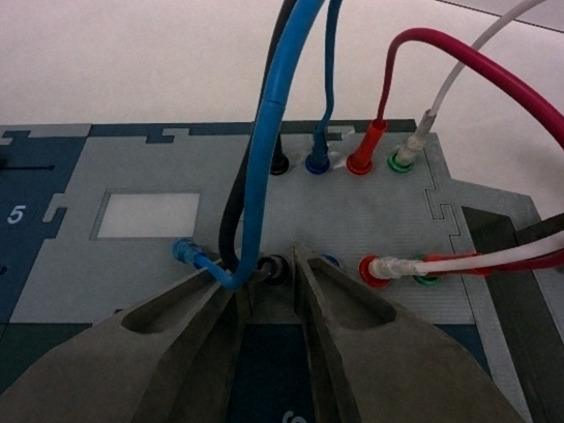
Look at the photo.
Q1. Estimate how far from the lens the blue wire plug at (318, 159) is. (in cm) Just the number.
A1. 11.3

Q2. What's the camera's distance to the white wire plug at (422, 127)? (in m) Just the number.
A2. 0.098

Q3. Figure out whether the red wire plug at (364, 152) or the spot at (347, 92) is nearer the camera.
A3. red wire plug at (364, 152)

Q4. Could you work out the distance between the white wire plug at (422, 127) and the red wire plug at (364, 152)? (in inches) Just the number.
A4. 1.0

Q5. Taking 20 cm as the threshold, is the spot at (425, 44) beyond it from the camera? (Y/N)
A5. Y

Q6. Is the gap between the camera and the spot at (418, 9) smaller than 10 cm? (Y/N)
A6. N

